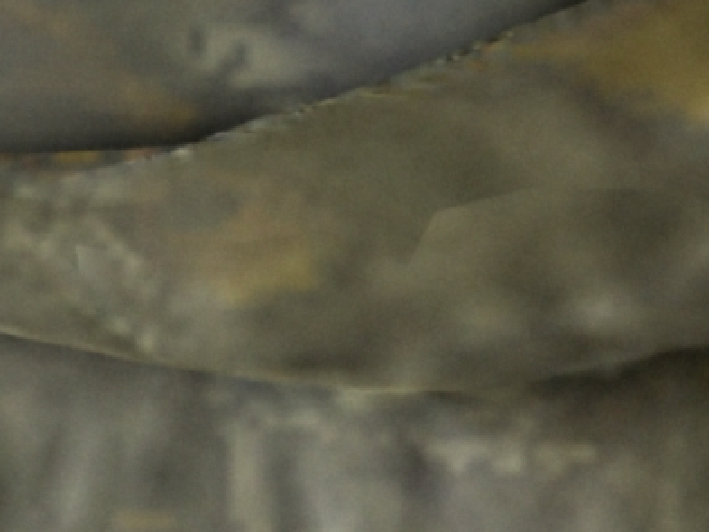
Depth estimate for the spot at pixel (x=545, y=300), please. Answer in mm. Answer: Roughly 39 mm from the viewpoint.
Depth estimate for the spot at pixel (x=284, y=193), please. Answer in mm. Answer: Roughly 39 mm from the viewpoint.
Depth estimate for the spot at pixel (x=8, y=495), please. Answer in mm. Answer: Roughly 63 mm from the viewpoint.
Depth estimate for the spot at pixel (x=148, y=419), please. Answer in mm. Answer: Roughly 61 mm from the viewpoint.
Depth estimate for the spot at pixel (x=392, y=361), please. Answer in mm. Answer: Roughly 43 mm from the viewpoint.
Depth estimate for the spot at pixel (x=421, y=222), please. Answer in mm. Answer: Roughly 38 mm from the viewpoint.
